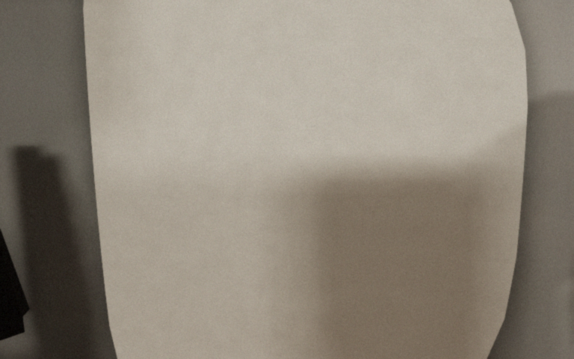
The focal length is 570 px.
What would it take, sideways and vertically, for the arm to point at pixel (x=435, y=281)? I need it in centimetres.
right: 1.7; down: 1.4
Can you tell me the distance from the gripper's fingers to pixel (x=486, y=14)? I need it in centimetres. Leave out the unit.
3.3
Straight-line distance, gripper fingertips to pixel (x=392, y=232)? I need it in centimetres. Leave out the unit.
1.5
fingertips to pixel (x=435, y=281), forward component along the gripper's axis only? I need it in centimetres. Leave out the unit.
0.8
